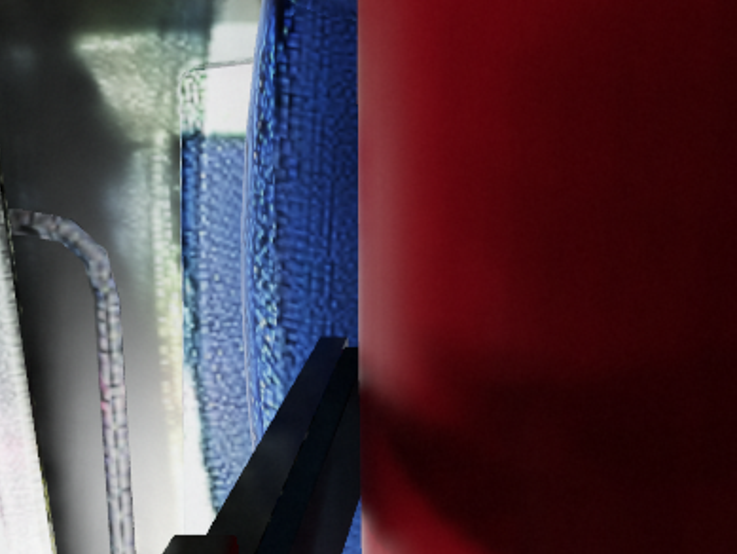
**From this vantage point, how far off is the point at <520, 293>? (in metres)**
~0.112 m

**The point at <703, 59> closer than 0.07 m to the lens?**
no

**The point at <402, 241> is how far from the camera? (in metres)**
~0.124 m

